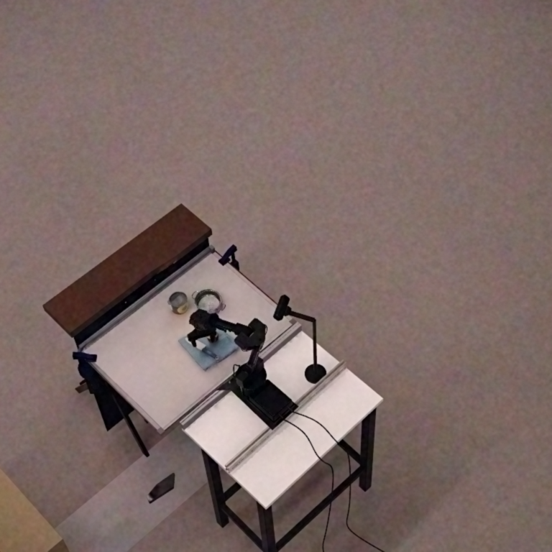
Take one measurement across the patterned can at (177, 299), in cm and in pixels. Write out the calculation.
Real size: about 8.3 cm
Endpoints: (174, 292), (184, 313)
Apparent size = sqrt((184 - 174)^2 + (313 - 292)^2) = 23 px
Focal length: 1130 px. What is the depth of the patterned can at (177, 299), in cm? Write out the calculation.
Depth = focal length * real size / apparent size = 1130 * 8.3 / 23 = 407.8 cm
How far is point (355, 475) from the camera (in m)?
4.240
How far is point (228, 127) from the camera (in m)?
5.552
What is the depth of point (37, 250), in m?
5.167
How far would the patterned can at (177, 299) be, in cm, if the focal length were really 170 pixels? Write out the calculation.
Depth = focal length * real size / apparent size = 170 * 8.3 / 23 = 61.3 cm
